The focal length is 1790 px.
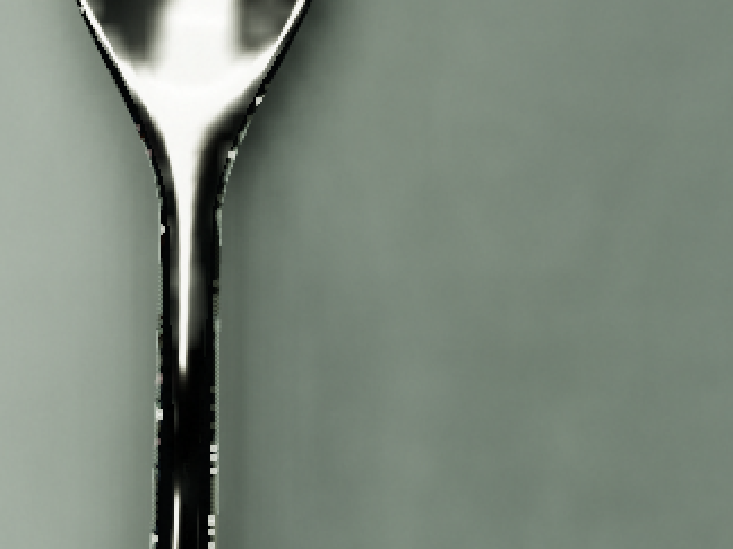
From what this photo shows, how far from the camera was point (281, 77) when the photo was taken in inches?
6.78

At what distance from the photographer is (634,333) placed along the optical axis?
0.597 ft

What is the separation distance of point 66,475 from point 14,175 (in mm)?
31

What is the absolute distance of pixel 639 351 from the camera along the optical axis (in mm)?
182

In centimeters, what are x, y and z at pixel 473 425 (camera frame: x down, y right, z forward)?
(1.5, 1.1, 18.2)

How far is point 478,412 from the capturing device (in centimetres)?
18.2

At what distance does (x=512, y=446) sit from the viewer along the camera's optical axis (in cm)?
18.3

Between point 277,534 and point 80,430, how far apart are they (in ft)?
0.075

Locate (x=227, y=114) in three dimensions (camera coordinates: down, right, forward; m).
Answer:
(-0.015, -0.013, 0.163)

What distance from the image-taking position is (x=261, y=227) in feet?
0.575

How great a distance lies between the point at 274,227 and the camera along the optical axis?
176 mm

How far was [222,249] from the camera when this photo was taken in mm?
175

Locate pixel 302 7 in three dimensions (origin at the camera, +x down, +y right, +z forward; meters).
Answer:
(-0.024, -0.006, 0.165)

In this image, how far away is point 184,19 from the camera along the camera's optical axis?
16.4cm
